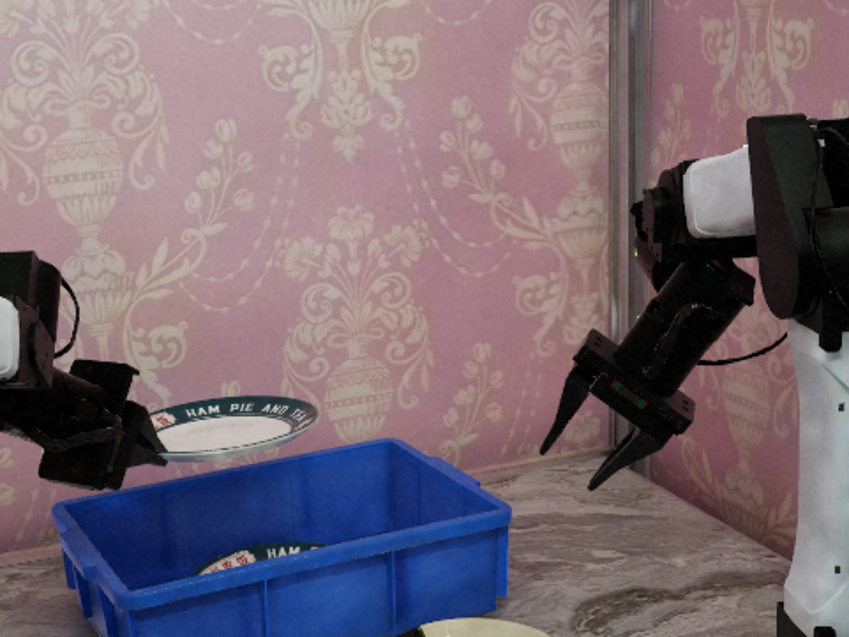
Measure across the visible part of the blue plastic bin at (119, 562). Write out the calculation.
Actual size ≈ 39.6 cm
Opposite edges: (77, 605), (511, 518)
Apparent size = √((511 − 77)² + (605 − 518)²) = 443 px
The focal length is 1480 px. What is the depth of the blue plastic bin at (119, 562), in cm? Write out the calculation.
Distance from the camera = focal length × actual size / apparent size = 1480 × 39.6 / 443 = 132.3 cm
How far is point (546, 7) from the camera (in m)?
1.603
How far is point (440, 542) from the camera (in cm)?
128.3
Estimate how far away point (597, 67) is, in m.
1.639
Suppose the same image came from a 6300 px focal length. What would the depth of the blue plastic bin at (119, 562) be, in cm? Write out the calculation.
Distance from the camera = focal length × actual size / apparent size = 6300 × 39.6 / 443 = 563.2 cm
